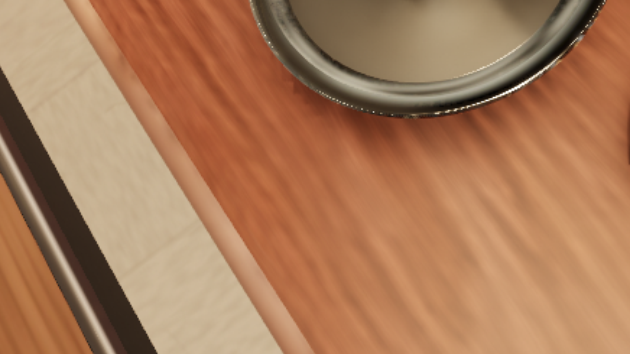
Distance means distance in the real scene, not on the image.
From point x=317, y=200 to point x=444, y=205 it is 3.9 centimetres.
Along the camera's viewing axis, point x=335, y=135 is 24.4 centimetres out.
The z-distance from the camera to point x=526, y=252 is 22.3 centimetres.
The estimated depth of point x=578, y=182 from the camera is 22.4 centimetres.
